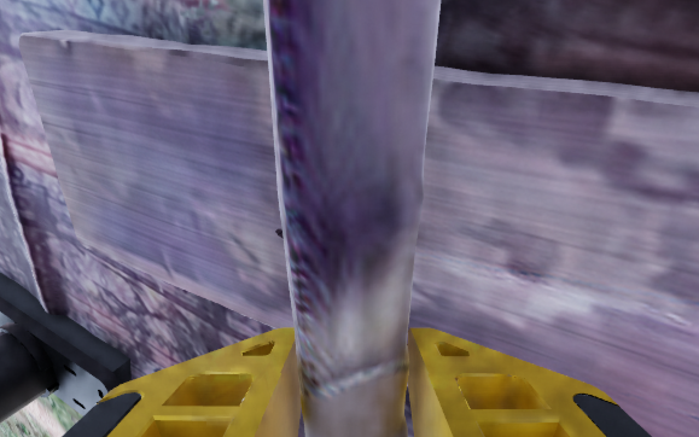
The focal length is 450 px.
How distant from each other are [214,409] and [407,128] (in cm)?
4.7

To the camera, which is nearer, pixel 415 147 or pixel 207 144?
pixel 415 147

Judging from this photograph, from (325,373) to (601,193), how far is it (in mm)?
82

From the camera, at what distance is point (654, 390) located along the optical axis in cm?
12.8

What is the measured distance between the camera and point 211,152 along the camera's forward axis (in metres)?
0.176

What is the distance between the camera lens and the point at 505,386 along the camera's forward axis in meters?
0.075

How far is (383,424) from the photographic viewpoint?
3.48 inches

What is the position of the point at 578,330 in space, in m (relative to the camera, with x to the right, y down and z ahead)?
(0.067, 0.033, 0.132)

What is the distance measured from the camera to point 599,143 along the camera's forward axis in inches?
4.27

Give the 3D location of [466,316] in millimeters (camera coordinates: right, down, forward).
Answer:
(39, 33, 149)

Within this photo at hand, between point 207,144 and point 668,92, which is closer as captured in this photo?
point 668,92

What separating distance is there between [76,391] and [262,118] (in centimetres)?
33.1

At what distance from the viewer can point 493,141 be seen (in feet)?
0.397

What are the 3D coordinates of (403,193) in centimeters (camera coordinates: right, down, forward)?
(0.7, -0.3, 6.2)

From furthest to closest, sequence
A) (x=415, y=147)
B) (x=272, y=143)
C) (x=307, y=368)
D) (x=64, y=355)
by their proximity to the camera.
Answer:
(x=64, y=355) > (x=272, y=143) > (x=307, y=368) > (x=415, y=147)

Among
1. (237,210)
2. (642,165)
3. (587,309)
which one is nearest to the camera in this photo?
(642,165)

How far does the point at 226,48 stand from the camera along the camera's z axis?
0.557 feet

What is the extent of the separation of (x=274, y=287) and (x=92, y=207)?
11.9 cm

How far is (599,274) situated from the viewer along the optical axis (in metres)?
0.122

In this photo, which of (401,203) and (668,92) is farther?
(668,92)

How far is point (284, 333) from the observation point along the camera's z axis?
91mm

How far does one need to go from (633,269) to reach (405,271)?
0.080m

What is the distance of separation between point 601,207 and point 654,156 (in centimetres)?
1.7
